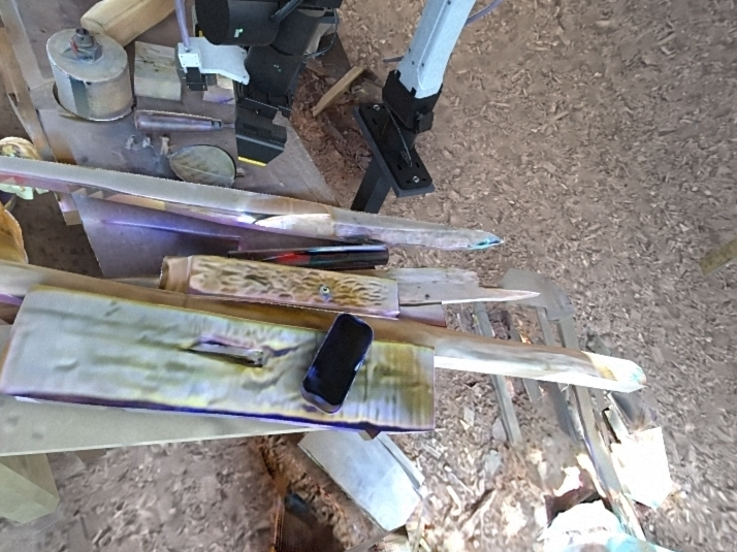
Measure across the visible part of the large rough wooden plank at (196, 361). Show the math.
Physical size: about 45.3 cm
Edge pixels: (7, 339), (434, 390)
Size in pixels = sqrt((434 - 7)^2 + (390 - 339)^2) = 430 px
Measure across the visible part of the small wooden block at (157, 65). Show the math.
Physical size: about 9.1 cm
Edge pixels: (157, 44), (157, 98)
Size in pixels = 98 - 44 = 54 px
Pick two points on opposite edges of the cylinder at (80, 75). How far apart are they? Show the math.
Physical size: about 10.1 cm
Edge pixels: (54, 80), (128, 68)
Size in pixels = sqrt((128 - 54)^2 + (80 - 68)^2) = 75 px
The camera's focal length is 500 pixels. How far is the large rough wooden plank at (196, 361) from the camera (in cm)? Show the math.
Distance = focal length * physical size / size in pixels = 500 * 45.3 / 430 = 52.7 cm
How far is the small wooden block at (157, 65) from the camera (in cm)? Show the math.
Distance = focal length * physical size / size in pixels = 500 * 9.1 / 54 = 84.3 cm
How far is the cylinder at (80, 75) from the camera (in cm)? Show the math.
Distance = focal length * physical size / size in pixels = 500 * 10.1 / 75 = 67.3 cm
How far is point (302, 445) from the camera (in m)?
1.31
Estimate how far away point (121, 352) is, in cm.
51.2
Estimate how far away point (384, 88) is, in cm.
81.1
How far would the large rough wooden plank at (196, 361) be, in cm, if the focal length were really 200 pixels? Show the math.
Distance = focal length * physical size / size in pixels = 200 * 45.3 / 430 = 21.1 cm
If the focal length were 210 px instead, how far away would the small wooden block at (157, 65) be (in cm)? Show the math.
Distance = focal length * physical size / size in pixels = 210 * 9.1 / 54 = 35.4 cm
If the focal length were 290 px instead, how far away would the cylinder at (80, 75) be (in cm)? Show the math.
Distance = focal length * physical size / size in pixels = 290 * 10.1 / 75 = 39.1 cm
